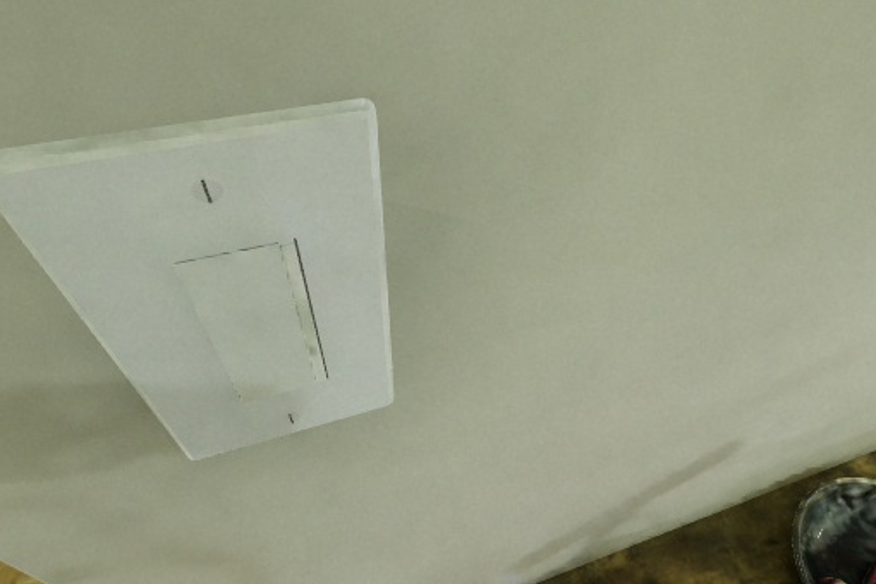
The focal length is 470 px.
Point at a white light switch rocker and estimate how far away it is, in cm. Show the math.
Position in the image: (236, 303)
Edges: (208, 333), (296, 309)
Size in the image = √((296 − 208)² + (333 − 309)²) = 91 px
Real size ≈ 2.5 cm
Distance = focal length × real size ÷ size in the image = 470 × 2.5 ÷ 91 = 12.9 cm
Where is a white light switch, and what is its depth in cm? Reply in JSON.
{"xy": [311, 164], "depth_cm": 10.6}
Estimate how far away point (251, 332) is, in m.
0.14
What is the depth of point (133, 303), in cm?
11.7
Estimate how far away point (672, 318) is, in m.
0.22
